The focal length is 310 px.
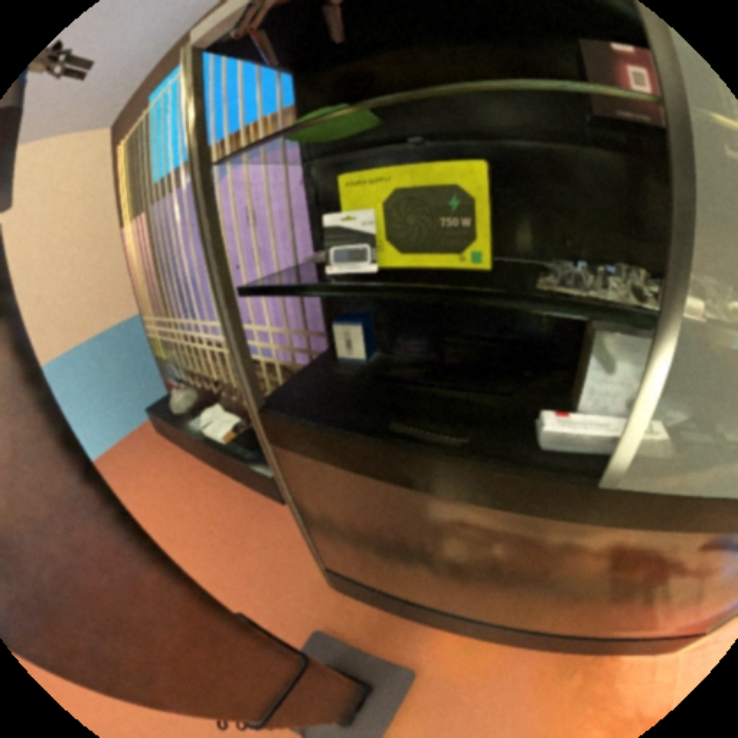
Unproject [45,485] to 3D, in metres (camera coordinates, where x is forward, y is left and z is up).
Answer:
(0.083, 0.150, -0.054)

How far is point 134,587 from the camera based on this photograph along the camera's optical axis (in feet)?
0.397

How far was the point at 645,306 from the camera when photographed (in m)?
0.275

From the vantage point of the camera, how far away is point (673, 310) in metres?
0.217

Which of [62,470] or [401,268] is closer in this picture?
[62,470]

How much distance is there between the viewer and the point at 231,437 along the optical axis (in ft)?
5.520

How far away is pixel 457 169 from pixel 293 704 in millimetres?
860

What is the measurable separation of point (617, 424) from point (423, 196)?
1.677 ft

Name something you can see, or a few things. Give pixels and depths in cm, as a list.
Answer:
- circuit board [588,281]: 34.6 cm
- crumpled white paper [212,421]: 174.3 cm
- long white box [577,428]: 44.1 cm
- white flash drive package [361,251]: 50.8 cm
- yellow power supply box [457,199]: 42.4 cm

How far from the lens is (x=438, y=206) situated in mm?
442

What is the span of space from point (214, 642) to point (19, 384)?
248mm

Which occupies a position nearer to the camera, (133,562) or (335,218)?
(133,562)

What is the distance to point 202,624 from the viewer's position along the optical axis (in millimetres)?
165

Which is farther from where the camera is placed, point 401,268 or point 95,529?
point 401,268

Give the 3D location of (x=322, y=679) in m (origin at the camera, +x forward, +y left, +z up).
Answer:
(0.349, 0.081, -0.535)

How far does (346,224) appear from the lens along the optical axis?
1.678 ft

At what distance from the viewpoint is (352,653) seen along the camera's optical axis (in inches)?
31.47

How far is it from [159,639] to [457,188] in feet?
2.031
